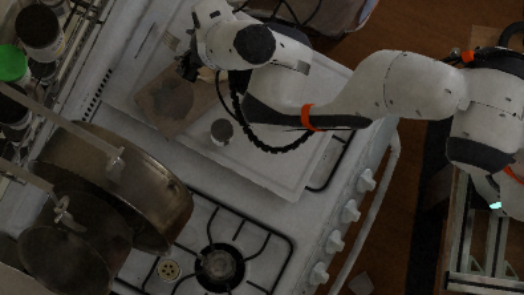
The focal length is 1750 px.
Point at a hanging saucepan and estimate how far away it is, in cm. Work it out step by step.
Pixel: (98, 230)
Edges: (31, 223), (120, 267)
Size in the image = √((120 - 31)² + (267 - 223)²) = 99 px
Real size ≈ 14.6 cm
Distance from the camera = focal length · real size / size in the image = 1750 · 14.6 / 99 = 258.1 cm
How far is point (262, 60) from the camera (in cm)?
298.0
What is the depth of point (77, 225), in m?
2.523
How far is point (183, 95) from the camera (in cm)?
345.0
